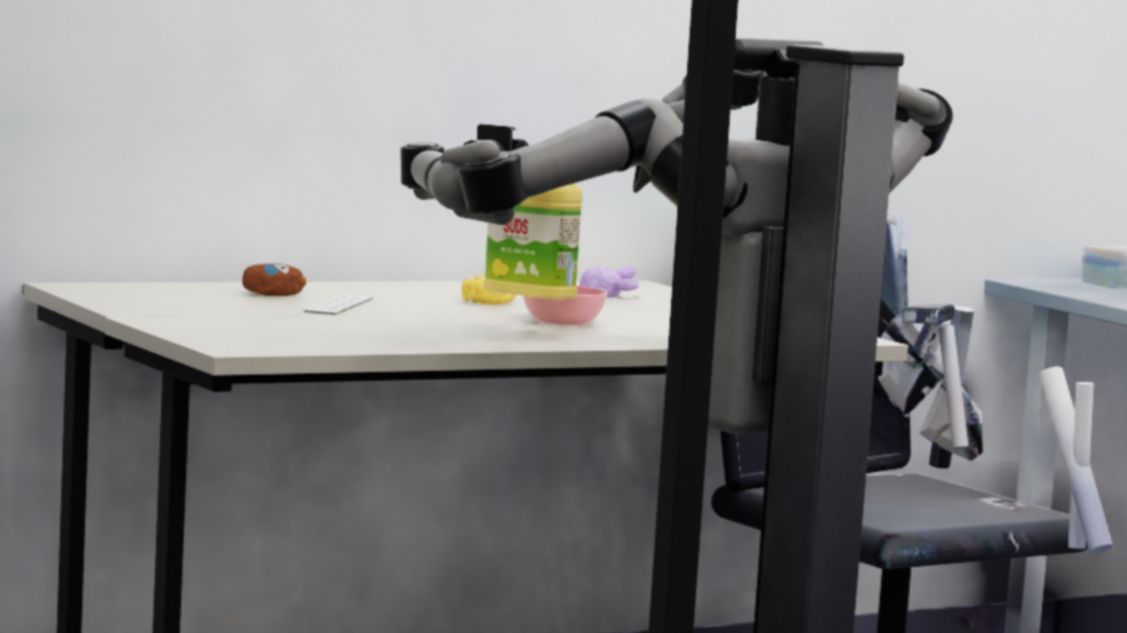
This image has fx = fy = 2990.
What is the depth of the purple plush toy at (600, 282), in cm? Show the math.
Physical size ≈ 10.1 cm
Edge pixels: (579, 282), (638, 282)
Size in pixels = 638 - 579 = 59 px
Distance = focal length × physical size / size in pixels = 2990 × 10.1 / 59 = 511.8 cm
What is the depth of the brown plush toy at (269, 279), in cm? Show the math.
Physical size ≈ 10.1 cm
Edge pixels: (242, 279), (306, 279)
Size in pixels = 306 - 242 = 64 px
Distance = focal length × physical size / size in pixels = 2990 × 10.1 / 64 = 471.9 cm
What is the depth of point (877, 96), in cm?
410.4
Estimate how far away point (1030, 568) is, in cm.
573.8
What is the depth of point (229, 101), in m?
4.87
